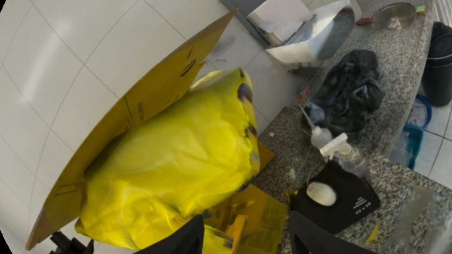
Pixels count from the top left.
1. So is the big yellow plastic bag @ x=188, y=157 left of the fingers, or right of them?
Easy: left.
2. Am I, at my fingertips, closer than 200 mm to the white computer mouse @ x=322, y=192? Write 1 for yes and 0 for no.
0
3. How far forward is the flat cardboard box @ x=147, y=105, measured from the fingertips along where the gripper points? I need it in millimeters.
183 mm from the fingertips.
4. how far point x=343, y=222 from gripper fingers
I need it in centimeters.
I estimate 35.7 cm.
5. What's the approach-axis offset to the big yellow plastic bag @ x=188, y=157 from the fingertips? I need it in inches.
4.1 in or so.
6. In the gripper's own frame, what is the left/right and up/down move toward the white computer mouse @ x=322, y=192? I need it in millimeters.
Move the gripper 188 mm to the right and 173 mm down.
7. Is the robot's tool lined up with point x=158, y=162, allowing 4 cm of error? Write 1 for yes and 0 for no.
0
